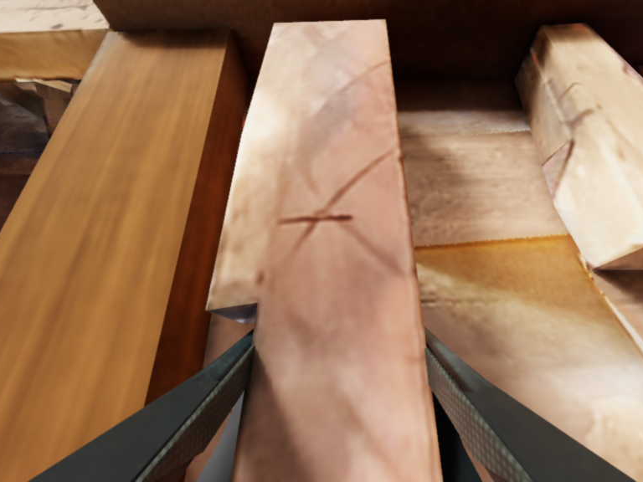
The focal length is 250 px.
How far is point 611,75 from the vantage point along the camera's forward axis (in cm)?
13.7

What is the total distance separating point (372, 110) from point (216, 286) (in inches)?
3.91

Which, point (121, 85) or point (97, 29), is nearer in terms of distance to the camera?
point (121, 85)

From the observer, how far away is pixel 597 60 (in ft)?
0.47

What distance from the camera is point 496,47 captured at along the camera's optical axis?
0.18 m

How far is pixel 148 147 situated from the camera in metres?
0.14

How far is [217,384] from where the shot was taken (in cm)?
5.9

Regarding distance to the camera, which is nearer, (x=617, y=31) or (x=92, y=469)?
(x=92, y=469)

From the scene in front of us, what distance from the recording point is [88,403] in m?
0.10

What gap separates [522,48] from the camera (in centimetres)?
17.7

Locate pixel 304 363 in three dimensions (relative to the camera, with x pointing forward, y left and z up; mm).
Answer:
(74, 5, -36)

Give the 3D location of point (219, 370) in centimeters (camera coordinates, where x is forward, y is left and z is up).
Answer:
(6.5, 2.5, -3.3)

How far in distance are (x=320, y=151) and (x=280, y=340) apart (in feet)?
0.25

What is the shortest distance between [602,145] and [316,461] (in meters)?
0.19

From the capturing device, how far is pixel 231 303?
0.272 feet

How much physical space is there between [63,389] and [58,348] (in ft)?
0.05

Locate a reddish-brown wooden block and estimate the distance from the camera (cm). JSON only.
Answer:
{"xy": [321, 222], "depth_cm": 9.2}

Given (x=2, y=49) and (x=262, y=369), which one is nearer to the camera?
(x=262, y=369)
